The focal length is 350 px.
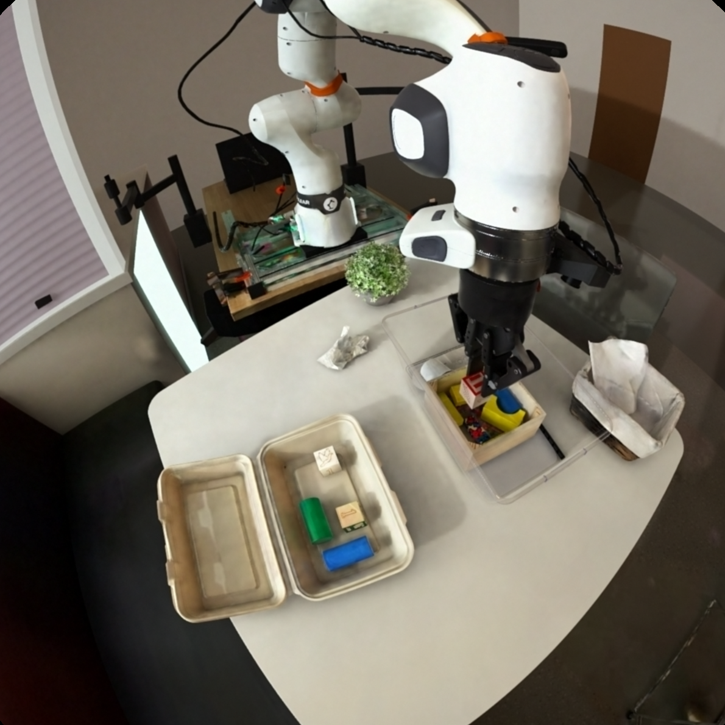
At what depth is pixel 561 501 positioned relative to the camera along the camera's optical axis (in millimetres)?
424

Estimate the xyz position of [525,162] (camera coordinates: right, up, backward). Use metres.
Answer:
(0.103, 0.127, -0.180)

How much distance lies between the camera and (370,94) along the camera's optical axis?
2.839 ft

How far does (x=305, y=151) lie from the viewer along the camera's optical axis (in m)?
0.65

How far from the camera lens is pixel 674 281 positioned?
642 mm

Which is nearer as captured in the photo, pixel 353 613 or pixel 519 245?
pixel 519 245

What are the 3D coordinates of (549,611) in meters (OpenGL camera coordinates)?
(0.243, -0.323, -0.326)

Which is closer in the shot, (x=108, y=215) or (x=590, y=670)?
(x=590, y=670)

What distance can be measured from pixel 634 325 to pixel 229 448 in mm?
1060

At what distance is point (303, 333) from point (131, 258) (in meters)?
0.60

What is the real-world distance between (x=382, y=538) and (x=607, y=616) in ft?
3.55

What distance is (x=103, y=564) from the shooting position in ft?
2.02

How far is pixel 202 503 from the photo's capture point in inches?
17.28

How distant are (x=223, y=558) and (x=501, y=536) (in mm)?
375

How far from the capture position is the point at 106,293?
742 millimetres

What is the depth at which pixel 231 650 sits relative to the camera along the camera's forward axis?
0.51 metres

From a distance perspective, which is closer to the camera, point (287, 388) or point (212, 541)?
point (212, 541)

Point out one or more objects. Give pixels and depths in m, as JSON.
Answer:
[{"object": "crumpled tissue", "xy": [345, 353], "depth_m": 0.637}, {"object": "green potted plant", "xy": [372, 273], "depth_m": 0.651}, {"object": "blue block", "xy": [353, 555], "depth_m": 0.385}]
